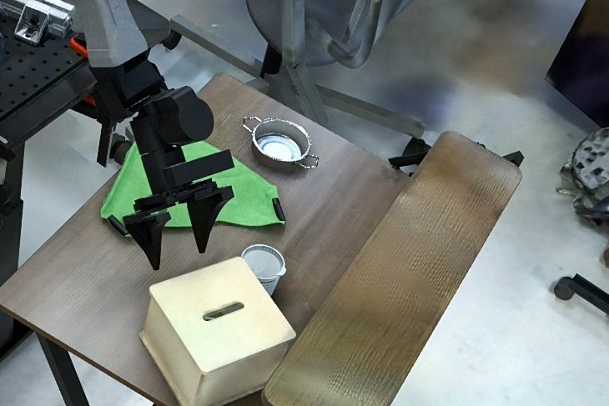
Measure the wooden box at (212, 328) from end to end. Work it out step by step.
Physical span: about 18.9 cm
Edge pixels: (180, 275), (251, 392)
Span in pixels = sqrt((251 - 180)^2 + (392 - 275)^2) = 137 px
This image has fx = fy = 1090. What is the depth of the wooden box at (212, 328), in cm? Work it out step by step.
Distance from the camera = focal length * physical span / span in pixels = 1090 * 18.9 / 137 = 150.4 cm
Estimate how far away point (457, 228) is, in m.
1.60
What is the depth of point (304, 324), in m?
1.58
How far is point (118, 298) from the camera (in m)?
1.52
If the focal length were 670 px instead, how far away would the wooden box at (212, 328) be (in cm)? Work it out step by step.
Distance from the camera = focal length * physical span / span in pixels = 670 * 18.9 / 137 = 92.4 cm
